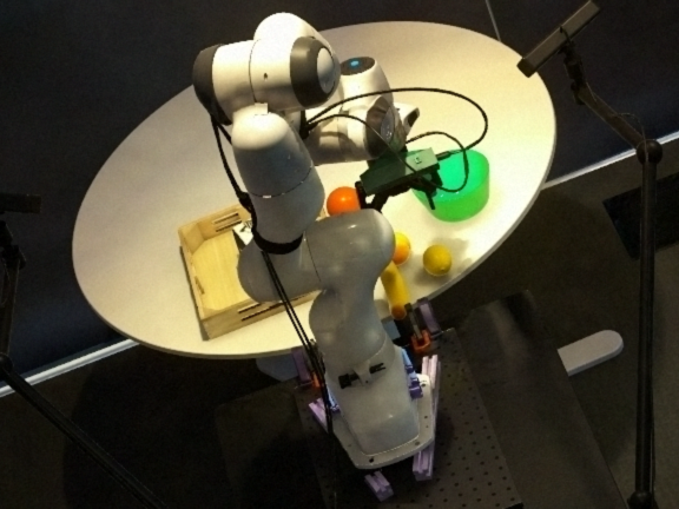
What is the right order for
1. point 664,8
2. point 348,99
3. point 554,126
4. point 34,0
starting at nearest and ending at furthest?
point 348,99 < point 554,126 < point 34,0 < point 664,8

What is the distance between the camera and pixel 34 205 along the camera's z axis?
3543mm

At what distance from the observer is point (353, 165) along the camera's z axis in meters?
4.426

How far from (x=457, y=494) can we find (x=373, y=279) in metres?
0.375

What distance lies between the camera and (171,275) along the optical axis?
14.237 ft

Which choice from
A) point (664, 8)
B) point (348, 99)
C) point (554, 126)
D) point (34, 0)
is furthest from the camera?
point (664, 8)

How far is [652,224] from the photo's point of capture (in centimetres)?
348.2

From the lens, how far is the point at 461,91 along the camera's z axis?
14.771ft

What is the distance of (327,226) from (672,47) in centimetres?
195.1

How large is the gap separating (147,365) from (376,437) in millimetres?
1790

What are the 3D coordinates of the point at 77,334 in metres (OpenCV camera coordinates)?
(-0.631, 0.191, 5.384)

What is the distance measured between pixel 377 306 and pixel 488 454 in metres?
0.523

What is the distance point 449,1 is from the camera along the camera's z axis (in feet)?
16.576

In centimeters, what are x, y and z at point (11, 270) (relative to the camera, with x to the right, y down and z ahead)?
(-52.6, 2.5, 358.5)

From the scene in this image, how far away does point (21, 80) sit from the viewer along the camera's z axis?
16.220 feet

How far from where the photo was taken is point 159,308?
14.020 feet

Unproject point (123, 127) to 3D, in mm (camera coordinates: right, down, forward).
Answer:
(-490, -287, 5070)

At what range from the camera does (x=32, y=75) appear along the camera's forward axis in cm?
494.3

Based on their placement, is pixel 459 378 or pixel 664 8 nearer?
pixel 459 378

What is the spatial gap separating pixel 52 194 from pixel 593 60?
1.291 metres

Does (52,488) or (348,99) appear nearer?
(348,99)

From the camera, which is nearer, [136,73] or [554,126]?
[554,126]

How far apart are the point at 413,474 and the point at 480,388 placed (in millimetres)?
215
